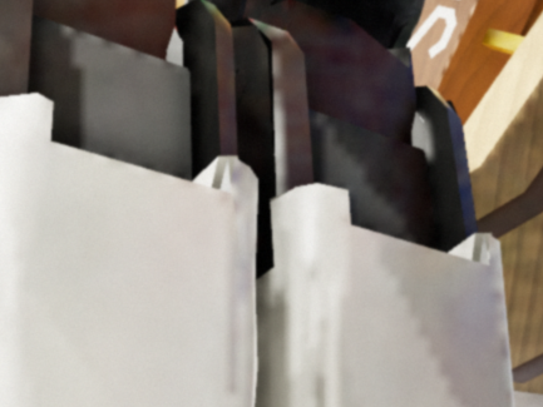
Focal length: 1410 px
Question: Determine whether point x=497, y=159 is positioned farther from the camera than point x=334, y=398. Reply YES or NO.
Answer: YES

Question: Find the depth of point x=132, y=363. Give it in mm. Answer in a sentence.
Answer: The depth is 66mm.

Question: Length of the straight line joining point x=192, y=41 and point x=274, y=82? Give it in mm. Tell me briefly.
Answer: Around 6mm, point to point.

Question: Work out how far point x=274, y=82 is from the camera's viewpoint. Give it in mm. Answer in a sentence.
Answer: I'd estimate 89mm.

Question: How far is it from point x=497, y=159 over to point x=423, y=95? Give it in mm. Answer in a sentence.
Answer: It comes to 106mm.

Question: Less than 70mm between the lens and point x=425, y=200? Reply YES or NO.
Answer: NO

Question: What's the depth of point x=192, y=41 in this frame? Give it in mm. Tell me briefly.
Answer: 88mm.

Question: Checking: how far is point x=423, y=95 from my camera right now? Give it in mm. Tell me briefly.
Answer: Estimated at 100mm.

